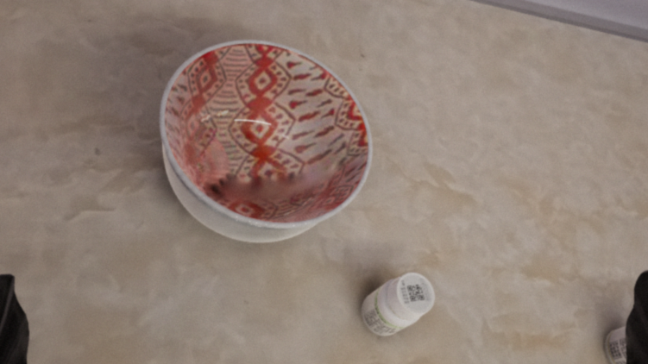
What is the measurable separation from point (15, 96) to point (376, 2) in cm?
30.2

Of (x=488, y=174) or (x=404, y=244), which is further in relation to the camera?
(x=488, y=174)

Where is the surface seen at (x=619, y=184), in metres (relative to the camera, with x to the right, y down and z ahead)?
(0.262, 0.002, 0.509)

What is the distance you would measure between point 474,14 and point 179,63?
293 mm

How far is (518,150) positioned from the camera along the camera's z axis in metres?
0.486

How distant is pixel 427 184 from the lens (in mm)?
438

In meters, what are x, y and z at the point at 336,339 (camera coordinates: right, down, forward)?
(0.008, 0.098, 0.358)

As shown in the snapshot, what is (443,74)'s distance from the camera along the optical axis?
0.497 m

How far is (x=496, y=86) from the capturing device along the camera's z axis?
1.684ft

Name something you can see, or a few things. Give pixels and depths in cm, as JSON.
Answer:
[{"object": "small white pill bottle", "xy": [374, 308], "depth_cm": 35.3}]

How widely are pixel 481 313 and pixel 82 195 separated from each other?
0.275m

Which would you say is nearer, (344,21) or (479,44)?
(344,21)

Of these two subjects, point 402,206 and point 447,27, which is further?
point 447,27

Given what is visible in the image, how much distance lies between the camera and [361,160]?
33.8 cm

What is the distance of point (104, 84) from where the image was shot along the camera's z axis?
0.384 m

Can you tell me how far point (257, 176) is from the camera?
372mm

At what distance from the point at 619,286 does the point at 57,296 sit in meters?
0.405

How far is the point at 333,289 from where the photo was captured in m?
0.373
